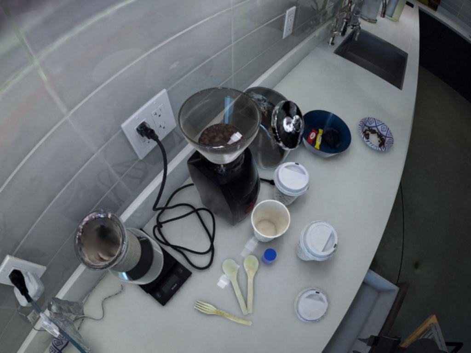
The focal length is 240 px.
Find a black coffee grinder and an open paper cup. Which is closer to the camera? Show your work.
Black coffee grinder: pixel (213, 181), depth ≈ 45.1 cm
Open paper cup: pixel (278, 219), depth ≈ 58.6 cm
Compare the depths: 45.1 < 58.6
Closer: black coffee grinder
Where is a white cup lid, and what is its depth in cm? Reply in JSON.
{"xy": [308, 311], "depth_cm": 49.7}
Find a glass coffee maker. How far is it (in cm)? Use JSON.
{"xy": [134, 269], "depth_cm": 44.2}
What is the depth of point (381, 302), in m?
0.613
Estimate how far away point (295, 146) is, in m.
0.606
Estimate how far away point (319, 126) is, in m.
0.773
